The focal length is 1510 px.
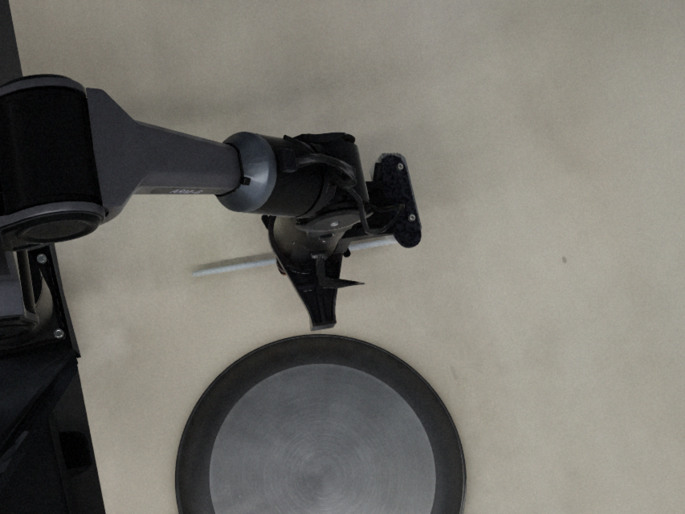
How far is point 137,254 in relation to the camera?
1378 millimetres

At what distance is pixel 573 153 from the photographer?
1442mm

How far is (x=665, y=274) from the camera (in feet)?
4.659

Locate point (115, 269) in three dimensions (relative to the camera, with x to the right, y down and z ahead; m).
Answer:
(-0.208, 0.011, 1.373)

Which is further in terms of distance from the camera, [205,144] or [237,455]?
[237,455]

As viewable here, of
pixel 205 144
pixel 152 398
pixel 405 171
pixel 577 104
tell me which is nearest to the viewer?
pixel 205 144

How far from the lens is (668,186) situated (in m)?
1.442

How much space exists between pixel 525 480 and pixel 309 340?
23.2 cm

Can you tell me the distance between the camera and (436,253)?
4.608 feet

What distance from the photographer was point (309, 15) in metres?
1.452

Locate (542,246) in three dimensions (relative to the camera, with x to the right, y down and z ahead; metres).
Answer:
(0.188, -0.010, 1.416)

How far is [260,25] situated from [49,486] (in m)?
0.662

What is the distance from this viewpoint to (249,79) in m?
1.430

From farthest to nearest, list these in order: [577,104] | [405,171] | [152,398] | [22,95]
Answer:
[577,104] → [152,398] → [405,171] → [22,95]

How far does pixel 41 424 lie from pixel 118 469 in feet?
0.390

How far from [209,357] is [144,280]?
9.3 cm

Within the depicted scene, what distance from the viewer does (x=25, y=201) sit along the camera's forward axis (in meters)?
0.926

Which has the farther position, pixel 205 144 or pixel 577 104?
pixel 577 104

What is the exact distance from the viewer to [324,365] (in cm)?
135.0

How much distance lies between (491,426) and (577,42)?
38.9 centimetres

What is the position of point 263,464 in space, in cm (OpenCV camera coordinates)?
(-6.9, 18.3, 132.3)

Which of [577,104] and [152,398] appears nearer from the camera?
[152,398]

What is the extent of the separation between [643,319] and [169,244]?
44.6 cm
